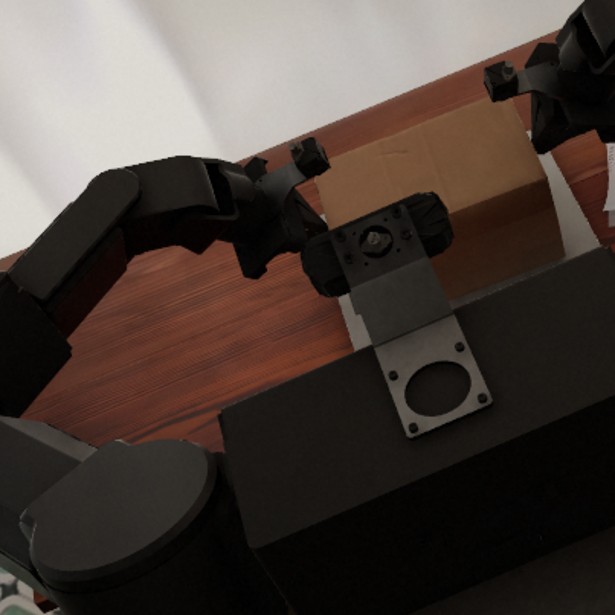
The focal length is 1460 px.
[request] What is the depth value of the surface at 269,423?
a: 0.9 m
b: 3.2 m
c: 6.1 m
d: 1.7 m
[reply] a
[request] Pick the nearer of the surface at 96,243 and the surface at 103,428.
a: the surface at 103,428
b: the surface at 96,243
[reply] b
[request] How far from the camera would you say the surface at 43,344 is?
a: 1.2 m
b: 0.6 m
[reply] a
[request] What's the depth to the surface at 444,574?
a: 0.9 m
b: 1.5 m
[reply] a
[request] How far back is the surface at 133,316 relative to the surface at 86,293, as seen by the camera?
a: 0.3 m
b: 0.2 m
c: 0.6 m
[reply] a
